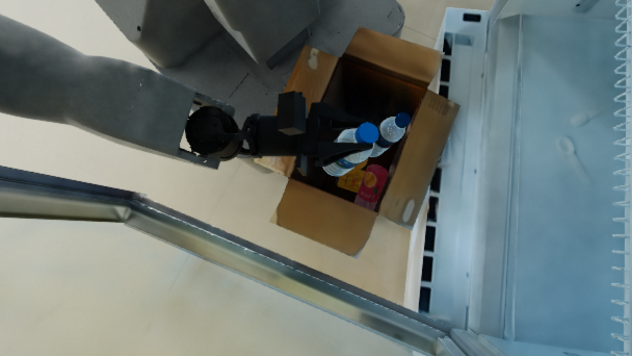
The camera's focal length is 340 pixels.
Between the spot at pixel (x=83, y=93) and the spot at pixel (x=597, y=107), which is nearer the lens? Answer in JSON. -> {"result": "spot at pixel (x=83, y=93)"}
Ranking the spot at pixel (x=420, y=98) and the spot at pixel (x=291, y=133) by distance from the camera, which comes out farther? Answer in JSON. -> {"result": "spot at pixel (x=420, y=98)"}
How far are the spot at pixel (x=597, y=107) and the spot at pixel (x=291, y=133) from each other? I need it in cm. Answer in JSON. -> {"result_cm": 49.7}
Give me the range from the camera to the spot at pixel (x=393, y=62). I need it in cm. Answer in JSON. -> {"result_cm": 59.9}
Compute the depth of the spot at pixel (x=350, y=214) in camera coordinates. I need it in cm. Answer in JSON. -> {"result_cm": 55.7}
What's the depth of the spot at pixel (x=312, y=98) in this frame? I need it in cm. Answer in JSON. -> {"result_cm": 59.6}
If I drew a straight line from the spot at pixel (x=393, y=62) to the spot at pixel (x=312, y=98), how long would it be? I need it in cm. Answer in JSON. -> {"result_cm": 15.7}
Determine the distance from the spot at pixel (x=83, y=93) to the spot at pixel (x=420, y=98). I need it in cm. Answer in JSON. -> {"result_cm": 50.2}
